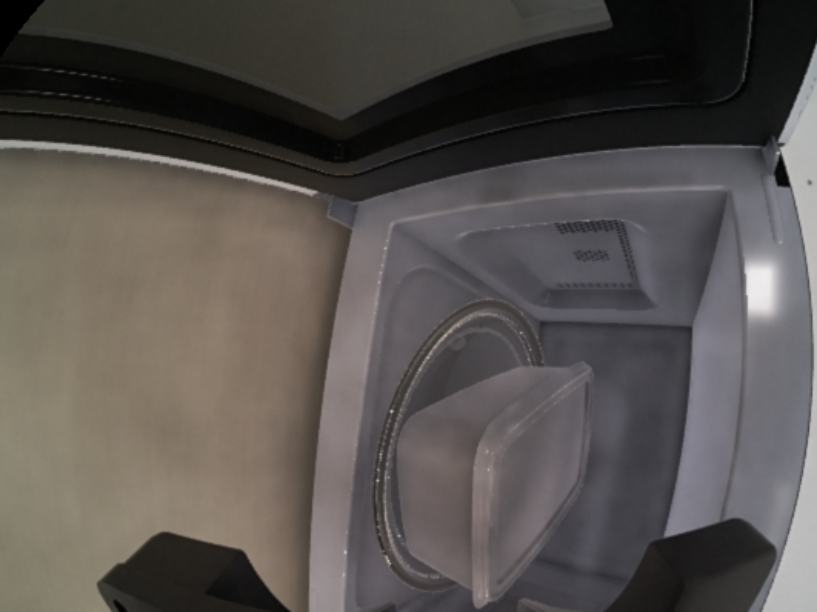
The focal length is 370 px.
(1) In order to align with the spot at (173,357), should the arm translate left or right?
Solution: Left.
(2) Need to align with the white plastic container lid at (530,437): what's my horizontal and vertical correction? Say it as you would aloud.
Solution: Four centimetres right / four centimetres up.
(3) Distance of the spot at (203,131) from the gripper fingertips? Say it as you would aloud.
Solution: Twenty-two centimetres.
(4) Please report the left/right offset of the spot at (165,272) from the gripper. Say it as you would aloud.
Solution: Fifteen centimetres left.
(5) How far is the white plastic container lid from where the picture was taken? Say it as you would aloud.
Solution: Twenty-one centimetres.
(6) please estimate depth for the spot at (173,357)
Say it as you would aloud.
Solution: Fifteen centimetres.
(7) In the approach direction, what's the distance between the fingertips and the spot at (165,272)? Say it as you would aloud.
Solution: Four centimetres.
